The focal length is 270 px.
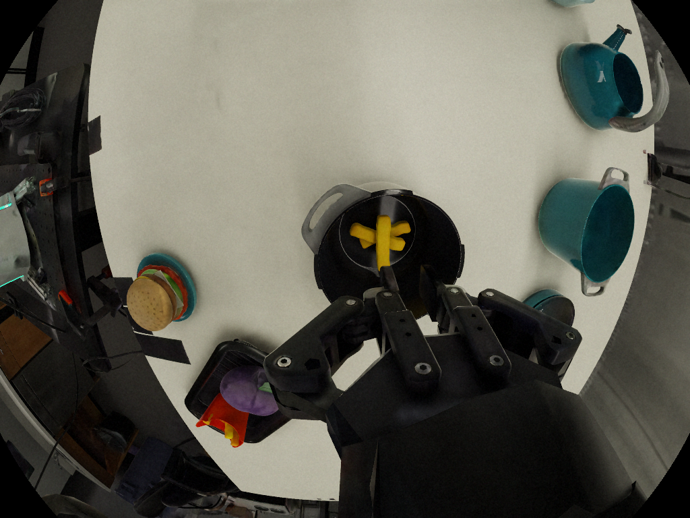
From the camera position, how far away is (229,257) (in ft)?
0.939

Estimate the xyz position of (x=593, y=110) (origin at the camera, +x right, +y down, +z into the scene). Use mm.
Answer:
(292, -175, 178)

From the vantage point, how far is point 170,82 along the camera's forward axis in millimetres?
209

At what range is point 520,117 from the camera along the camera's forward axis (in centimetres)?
22.3

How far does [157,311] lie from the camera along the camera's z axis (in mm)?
240

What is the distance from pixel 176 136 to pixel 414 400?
320 millimetres

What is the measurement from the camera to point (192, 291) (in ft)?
0.949

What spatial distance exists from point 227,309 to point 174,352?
0.497ft

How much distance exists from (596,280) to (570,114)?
0.206 m

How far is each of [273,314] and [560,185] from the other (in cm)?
38.1

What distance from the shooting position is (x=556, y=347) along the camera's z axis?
77mm

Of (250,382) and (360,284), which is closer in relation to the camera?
(360,284)

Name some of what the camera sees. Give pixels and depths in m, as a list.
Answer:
- toy hamburger (155,308): 0.238 m
- tomato slice (185,293): 0.283 m
- teal kettle (593,93): 0.163 m
- yellow french fry (381,247): 0.242 m
- teal pot (576,234): 0.195 m

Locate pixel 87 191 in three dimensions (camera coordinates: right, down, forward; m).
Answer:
(-1.476, -0.385, 0.984)

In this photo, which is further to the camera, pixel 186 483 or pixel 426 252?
pixel 186 483

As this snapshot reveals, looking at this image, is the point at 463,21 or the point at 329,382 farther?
the point at 463,21

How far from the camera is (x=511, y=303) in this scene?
111 millimetres

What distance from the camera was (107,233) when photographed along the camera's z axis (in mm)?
275
